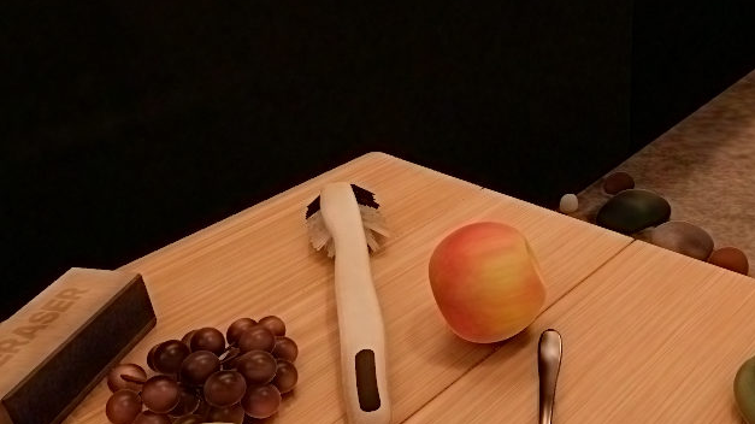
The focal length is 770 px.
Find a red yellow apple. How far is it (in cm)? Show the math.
Position in the image: (488, 307)
Endpoints: (460, 227), (514, 335)
Apparent size = sqrt((514 - 460)^2 + (335 - 227)^2) = 121 px
Physical size: about 7.3 cm
Distance = focal length * physical size / apparent size = 770 * 7.3 / 121 = 46.5 cm
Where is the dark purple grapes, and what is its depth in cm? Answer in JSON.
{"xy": [267, 374], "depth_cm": 43.1}
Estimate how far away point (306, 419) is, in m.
0.435
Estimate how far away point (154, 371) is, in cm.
47.2
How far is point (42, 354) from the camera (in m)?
0.437
